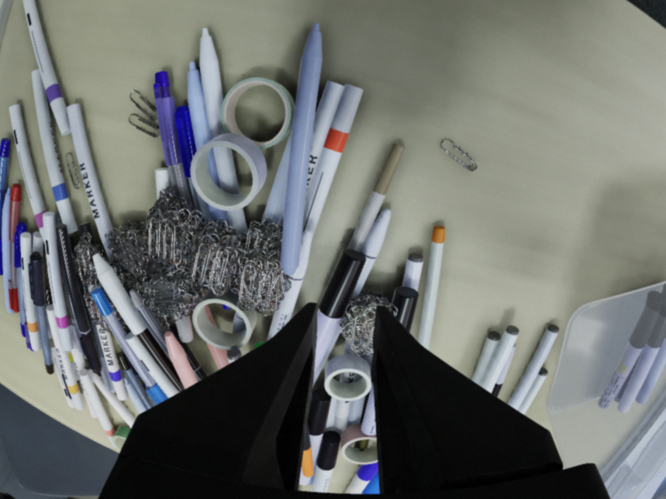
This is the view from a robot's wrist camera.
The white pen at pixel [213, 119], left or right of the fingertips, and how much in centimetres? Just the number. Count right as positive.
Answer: -8.4
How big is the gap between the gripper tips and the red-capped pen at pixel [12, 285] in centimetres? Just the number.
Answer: 36.4
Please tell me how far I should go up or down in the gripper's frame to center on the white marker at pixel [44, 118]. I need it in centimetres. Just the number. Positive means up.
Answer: 6.4
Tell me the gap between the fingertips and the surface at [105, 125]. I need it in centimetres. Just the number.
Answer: 22.6
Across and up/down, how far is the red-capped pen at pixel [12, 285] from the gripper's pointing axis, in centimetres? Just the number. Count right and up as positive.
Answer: -34.0, -8.7
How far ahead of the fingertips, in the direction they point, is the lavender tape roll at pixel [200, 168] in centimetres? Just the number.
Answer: 10.2
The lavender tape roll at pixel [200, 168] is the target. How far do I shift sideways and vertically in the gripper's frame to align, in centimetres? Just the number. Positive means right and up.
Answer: -8.9, 2.2
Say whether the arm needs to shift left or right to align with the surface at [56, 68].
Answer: left
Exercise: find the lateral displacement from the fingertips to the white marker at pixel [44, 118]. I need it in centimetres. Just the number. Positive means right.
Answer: -23.8
